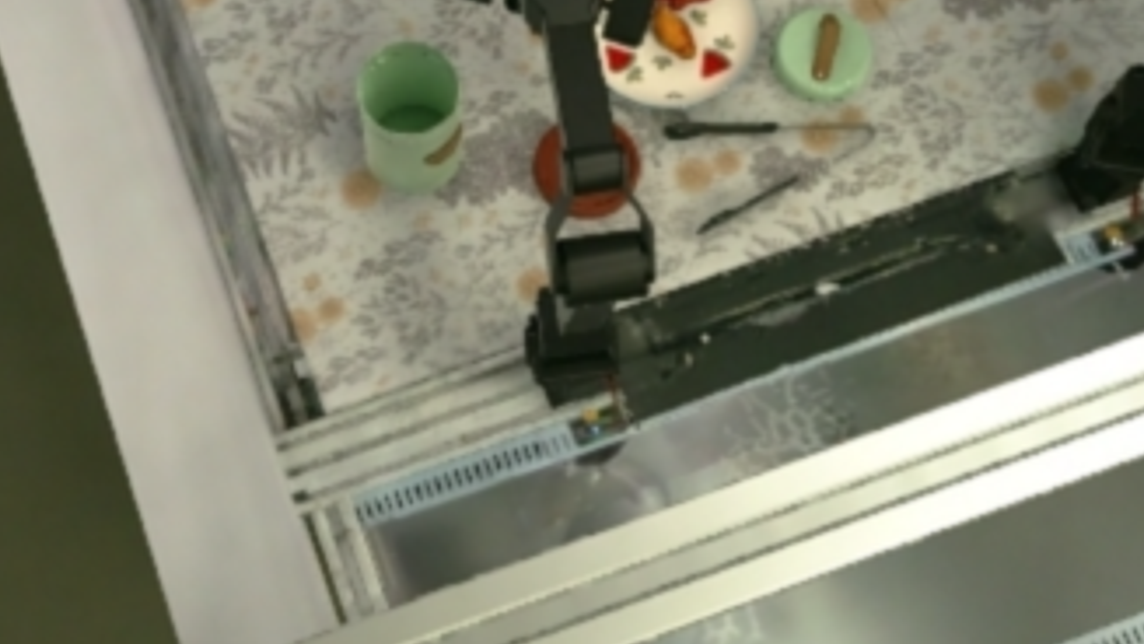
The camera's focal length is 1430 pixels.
Question: Would you mind estimating how wide the green lid at (x=823, y=75) is in feet? Format: JSON
Answer: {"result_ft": 0.4}

Question: Would you mind estimating how wide the tall green food container at (x=397, y=110) is in feet? Format: JSON
Answer: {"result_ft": 0.3}

Question: The green lid at (x=823, y=75) to the tall green food container at (x=397, y=110), how far in feet? Format: JSON
Answer: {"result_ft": 1.5}

Question: Looking at this photo, what's the depth of the tall green food container at (x=397, y=110) in feet? Format: JSON
Answer: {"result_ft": 5.2}

